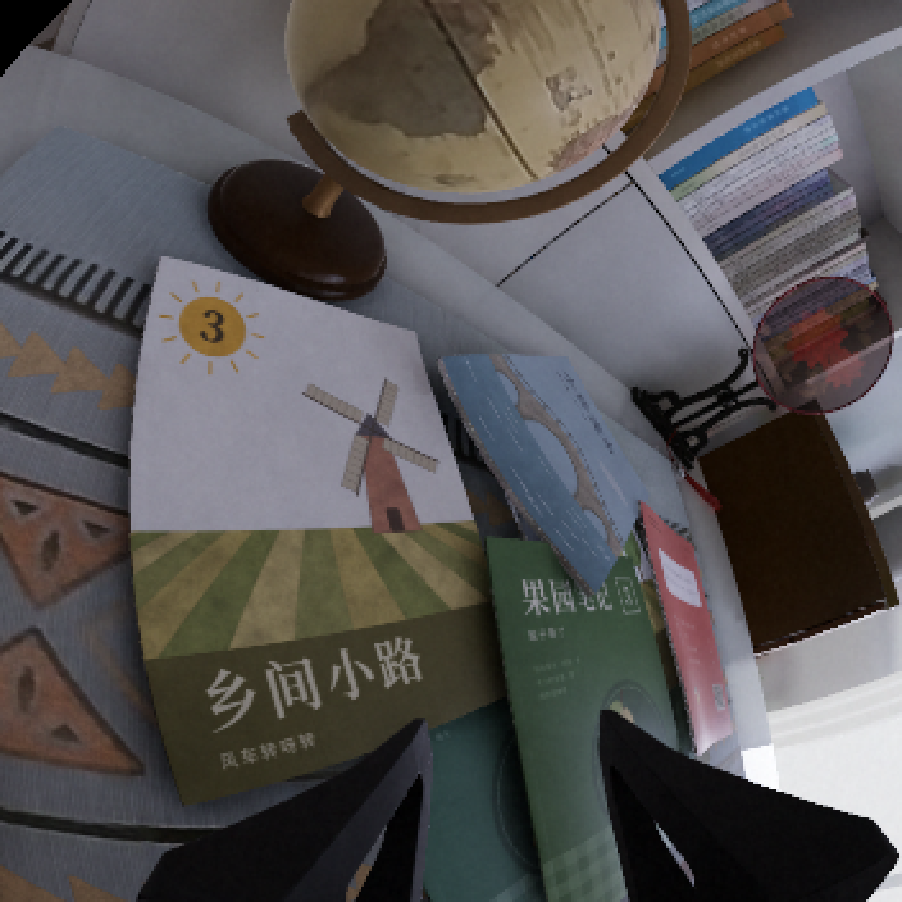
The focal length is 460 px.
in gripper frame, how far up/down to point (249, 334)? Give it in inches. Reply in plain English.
Move 4.6 inches up.
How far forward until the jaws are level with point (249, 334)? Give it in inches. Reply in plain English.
Point (249, 334): 4.3 inches.
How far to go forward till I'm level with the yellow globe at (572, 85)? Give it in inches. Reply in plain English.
Around 2.8 inches forward.
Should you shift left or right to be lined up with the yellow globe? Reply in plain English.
right
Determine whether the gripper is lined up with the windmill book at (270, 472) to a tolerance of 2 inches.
no
